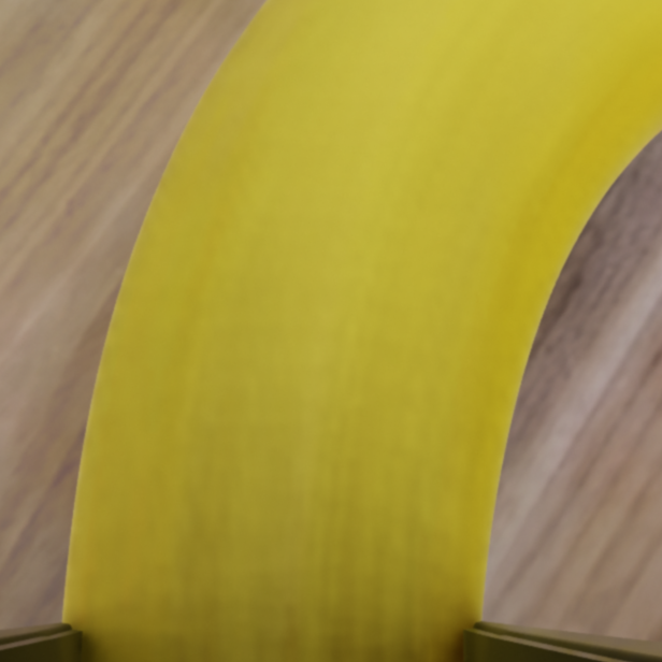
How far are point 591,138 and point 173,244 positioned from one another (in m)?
0.038

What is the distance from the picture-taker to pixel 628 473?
254 mm

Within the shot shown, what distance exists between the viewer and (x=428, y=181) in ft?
0.326

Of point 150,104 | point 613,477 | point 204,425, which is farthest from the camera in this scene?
point 150,104

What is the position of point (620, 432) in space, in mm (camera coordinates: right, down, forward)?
(60, 21, 257)

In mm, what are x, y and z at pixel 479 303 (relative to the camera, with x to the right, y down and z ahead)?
(12, -2, 101)

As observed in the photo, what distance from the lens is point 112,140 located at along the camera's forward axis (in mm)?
273

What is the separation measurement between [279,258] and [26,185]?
184 millimetres

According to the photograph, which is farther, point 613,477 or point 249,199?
point 613,477

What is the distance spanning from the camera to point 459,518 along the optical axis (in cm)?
9.8

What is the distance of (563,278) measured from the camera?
26.9 centimetres

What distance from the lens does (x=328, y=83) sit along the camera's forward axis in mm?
102

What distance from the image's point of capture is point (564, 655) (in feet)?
0.218

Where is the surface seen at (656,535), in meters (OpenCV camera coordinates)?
(0.065, 0.041, 0.250)

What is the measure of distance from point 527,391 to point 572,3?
15.7 centimetres

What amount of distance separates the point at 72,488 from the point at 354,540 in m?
0.164

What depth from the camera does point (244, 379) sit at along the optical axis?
3.62 inches

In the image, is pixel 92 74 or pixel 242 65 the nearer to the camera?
pixel 242 65

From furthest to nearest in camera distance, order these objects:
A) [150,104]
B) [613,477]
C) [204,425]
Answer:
1. [150,104]
2. [613,477]
3. [204,425]

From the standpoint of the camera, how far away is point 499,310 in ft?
0.338

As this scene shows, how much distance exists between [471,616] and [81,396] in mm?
165

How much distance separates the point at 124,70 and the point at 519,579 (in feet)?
0.460

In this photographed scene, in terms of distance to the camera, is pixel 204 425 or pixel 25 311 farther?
pixel 25 311
